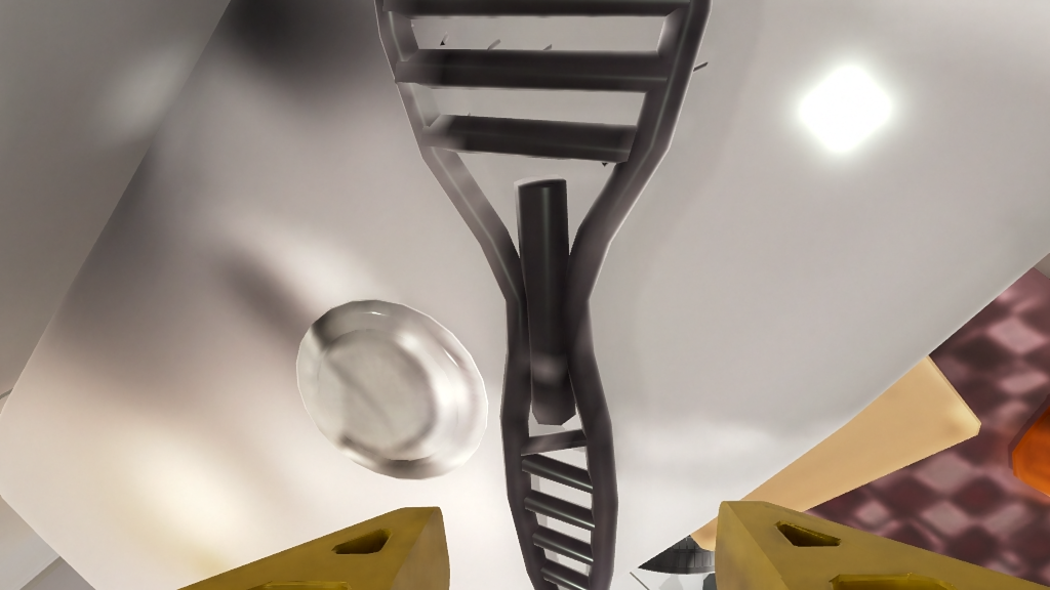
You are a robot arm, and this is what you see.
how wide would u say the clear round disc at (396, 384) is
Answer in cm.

5.2 cm

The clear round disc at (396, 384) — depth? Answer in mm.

169 mm

